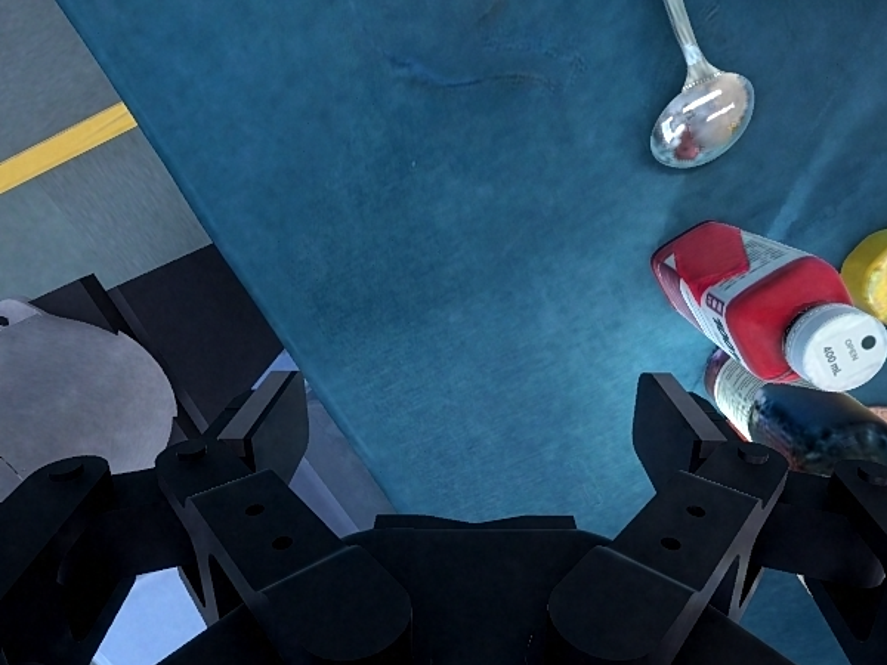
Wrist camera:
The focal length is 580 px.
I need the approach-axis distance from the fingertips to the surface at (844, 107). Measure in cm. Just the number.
29.5
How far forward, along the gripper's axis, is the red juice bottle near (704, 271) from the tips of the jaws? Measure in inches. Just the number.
8.2
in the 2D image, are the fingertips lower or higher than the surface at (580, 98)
Lower
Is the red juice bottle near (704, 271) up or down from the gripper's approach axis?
down
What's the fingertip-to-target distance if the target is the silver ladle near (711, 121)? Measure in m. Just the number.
0.305
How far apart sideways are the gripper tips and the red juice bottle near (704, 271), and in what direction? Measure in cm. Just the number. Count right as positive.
14.5
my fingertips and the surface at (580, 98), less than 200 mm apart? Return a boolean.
False
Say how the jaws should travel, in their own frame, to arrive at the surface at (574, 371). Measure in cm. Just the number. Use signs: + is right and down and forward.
[8.6, 11.8, 29.5]
